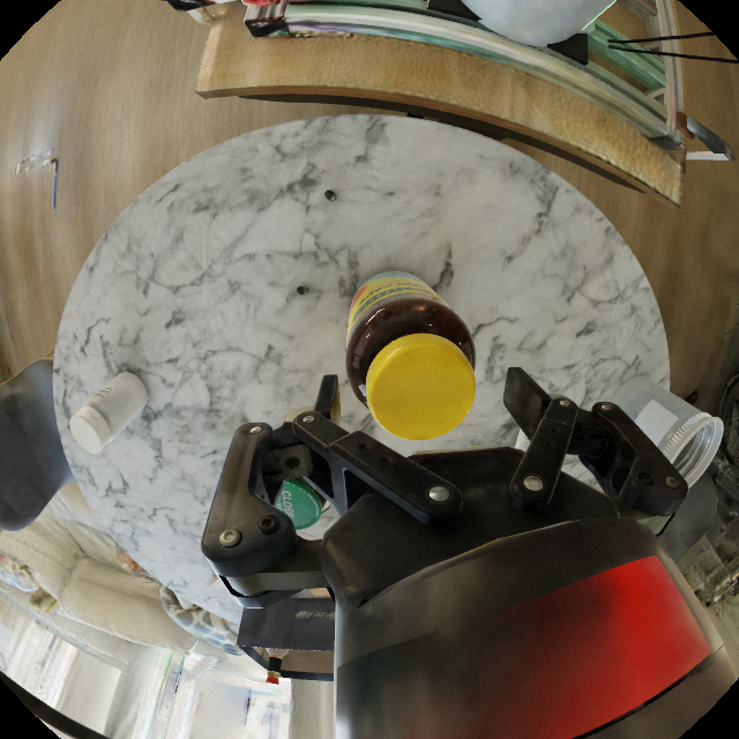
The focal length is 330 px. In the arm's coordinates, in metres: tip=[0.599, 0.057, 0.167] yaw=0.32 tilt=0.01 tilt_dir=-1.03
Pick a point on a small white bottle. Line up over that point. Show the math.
Small white bottle: pixel (131, 398)
Spot straight below the gripper: (394, 309)
Error right in the picture ≈ -0.290 m
Error up in the picture ≈ -0.070 m
Picture right, in the arm's axes = (cos(yaw), sin(yaw)) = (cos(0.32), sin(0.32)) = (0.949, 0.315)
Picture up, in the arm's axes = (-sin(yaw), cos(yaw)) = (-0.315, 0.949)
Move = error right × picture right + error up × picture up = -0.290 × (0.949, 0.315) + (-0.070) × (-0.315, 0.949) = (-0.253, -0.158) m
Target = tip + move = (0.599, 0.057) + (-0.253, -0.158) = (0.346, -0.101) m
Length of the move = √((-0.253)² + (-0.158)²) = 0.298 m
Lined up before moving (within 0.02 m)? 0.298 ≥ 0.02, so no
